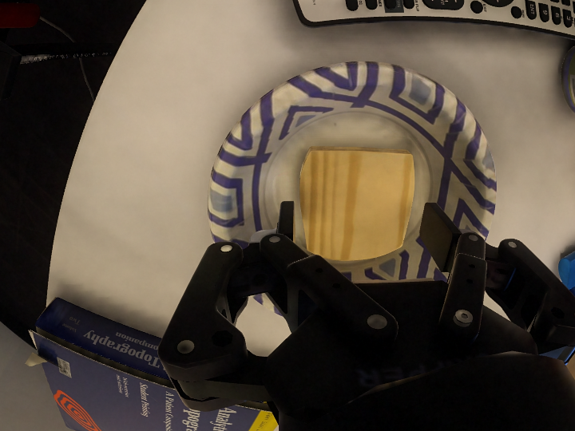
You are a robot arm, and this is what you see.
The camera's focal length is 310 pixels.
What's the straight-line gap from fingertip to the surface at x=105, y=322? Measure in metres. 0.239 m.
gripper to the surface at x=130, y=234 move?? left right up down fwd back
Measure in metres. Left: 0.151 m, then down: 0.023 m, then forward: 0.014 m.
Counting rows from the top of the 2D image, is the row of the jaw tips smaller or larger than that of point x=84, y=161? Larger.
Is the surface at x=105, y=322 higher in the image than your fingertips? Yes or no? No.
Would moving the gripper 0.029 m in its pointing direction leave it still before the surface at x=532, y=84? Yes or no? No.
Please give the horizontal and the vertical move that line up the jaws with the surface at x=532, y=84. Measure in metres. Right: 0.111 m, then up: 0.083 m.
